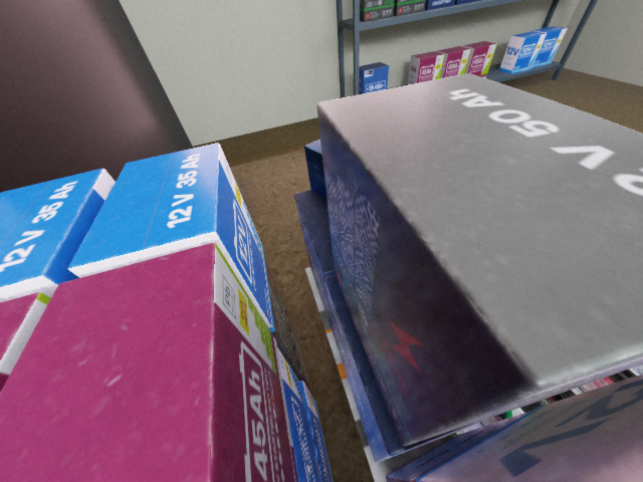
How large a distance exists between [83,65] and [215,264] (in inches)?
49.42

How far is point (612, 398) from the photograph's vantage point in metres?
0.125

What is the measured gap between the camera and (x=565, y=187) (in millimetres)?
99

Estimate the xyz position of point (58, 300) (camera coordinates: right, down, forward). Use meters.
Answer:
(-0.211, 0.048, 0.201)

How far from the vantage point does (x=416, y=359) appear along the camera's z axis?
124 millimetres

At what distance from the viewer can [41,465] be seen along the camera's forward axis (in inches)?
5.07

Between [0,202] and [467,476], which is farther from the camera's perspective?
[0,202]

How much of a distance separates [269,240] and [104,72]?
98.2 cm

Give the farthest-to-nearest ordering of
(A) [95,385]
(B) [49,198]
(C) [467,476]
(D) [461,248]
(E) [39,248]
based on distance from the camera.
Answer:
(B) [49,198] > (E) [39,248] > (A) [95,385] > (C) [467,476] > (D) [461,248]

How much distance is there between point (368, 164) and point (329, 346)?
834mm

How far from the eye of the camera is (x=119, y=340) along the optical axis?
0.563 ft

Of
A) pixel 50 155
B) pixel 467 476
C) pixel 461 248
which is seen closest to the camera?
pixel 461 248

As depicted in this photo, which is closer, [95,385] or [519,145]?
[519,145]

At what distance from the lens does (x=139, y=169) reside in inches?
13.39

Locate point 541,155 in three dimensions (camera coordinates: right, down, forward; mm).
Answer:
(102, -40, 116)

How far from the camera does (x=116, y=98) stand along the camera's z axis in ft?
3.547

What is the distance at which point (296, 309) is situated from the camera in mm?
962

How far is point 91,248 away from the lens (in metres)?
0.240

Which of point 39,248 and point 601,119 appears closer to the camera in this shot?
point 601,119

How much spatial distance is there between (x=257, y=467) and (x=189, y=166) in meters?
0.329

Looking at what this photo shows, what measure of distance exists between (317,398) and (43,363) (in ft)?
2.396

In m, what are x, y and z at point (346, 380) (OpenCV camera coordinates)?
(0.046, 0.261, 0.469)

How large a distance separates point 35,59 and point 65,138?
0.221 metres
